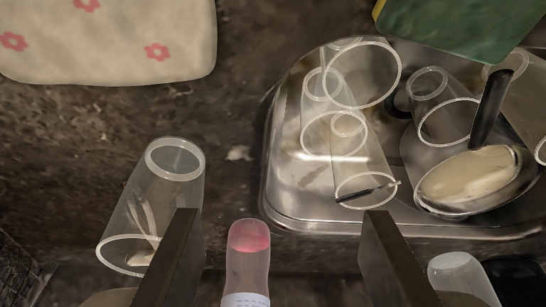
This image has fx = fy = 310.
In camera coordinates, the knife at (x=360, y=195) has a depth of 0.405 m.
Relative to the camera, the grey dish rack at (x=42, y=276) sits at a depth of 0.520 m.
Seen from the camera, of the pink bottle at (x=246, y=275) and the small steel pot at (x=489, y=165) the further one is the small steel pot.
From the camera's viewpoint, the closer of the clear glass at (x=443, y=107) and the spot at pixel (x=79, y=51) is the spot at pixel (x=79, y=51).
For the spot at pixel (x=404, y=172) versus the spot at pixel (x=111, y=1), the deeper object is the spot at pixel (x=404, y=172).
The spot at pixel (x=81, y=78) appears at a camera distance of 0.269 m.
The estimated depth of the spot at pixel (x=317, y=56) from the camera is 0.428 m.
